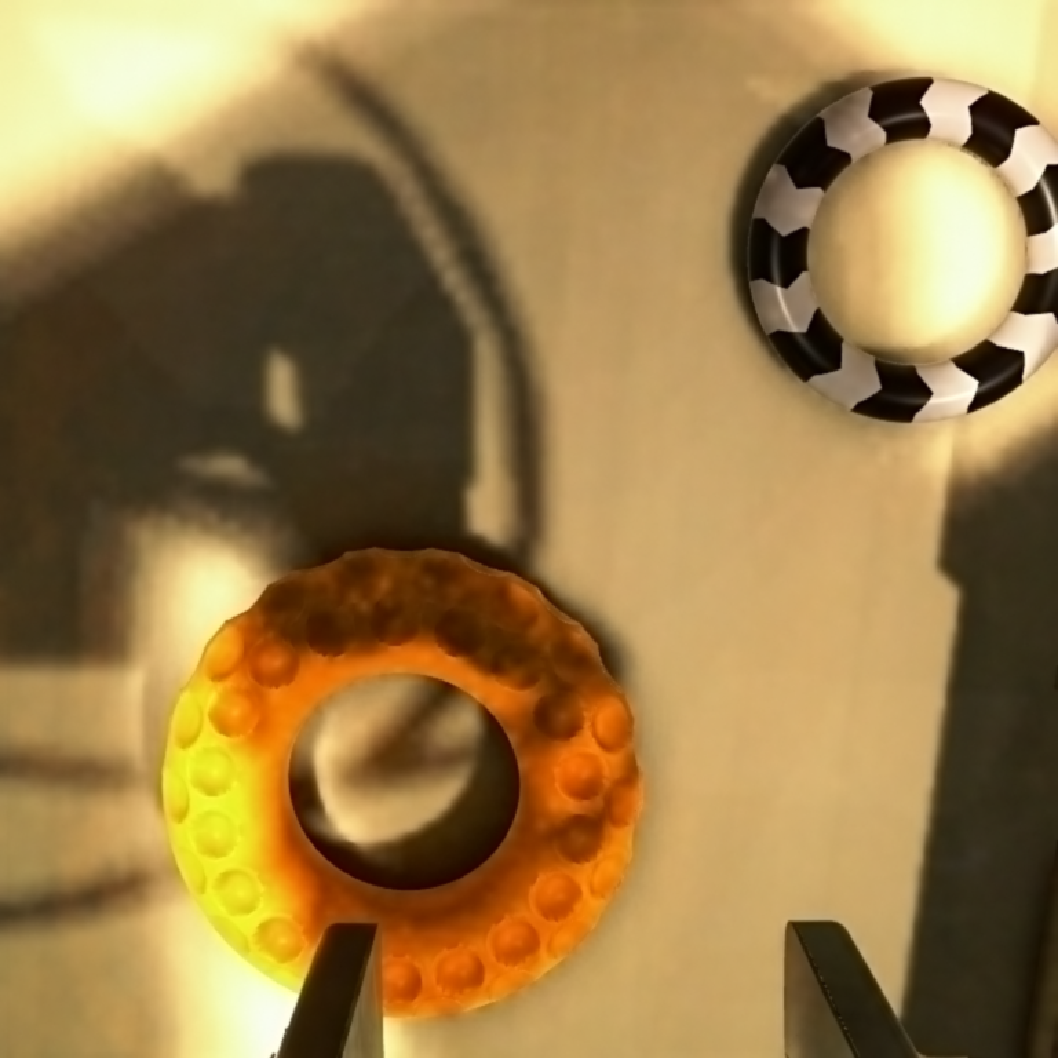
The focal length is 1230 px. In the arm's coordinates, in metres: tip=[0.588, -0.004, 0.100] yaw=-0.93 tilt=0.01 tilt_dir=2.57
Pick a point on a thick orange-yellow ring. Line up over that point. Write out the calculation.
Thick orange-yellow ring: pixel (283, 646)
Spot straight below the gripper: (572, 809)
Gap right in the image ≈ -0.051 m
Gap up in the image ≈ 0.028 m
Image right, in the arm's axes = (cos(yaw), sin(yaw)) = (cos(-0.93), sin(-0.93)) = (0.598, -0.802)
Image up, in the arm's axes = (-sin(yaw), cos(yaw)) = (0.802, 0.598)
Move = gap right × image right + gap up × image up = -0.051 × (0.598, -0.802) + 0.028 × (0.802, 0.598) = (-0.008, 0.058) m
Target = tip + move = (0.588, -0.004) + (-0.008, 0.058) = (0.580, 0.054) m
Distance to move = √((-0.008)² + 0.058²) = 0.059 m
Already lined up (within 0.02 m)? 0.059 ≥ 0.02, so no
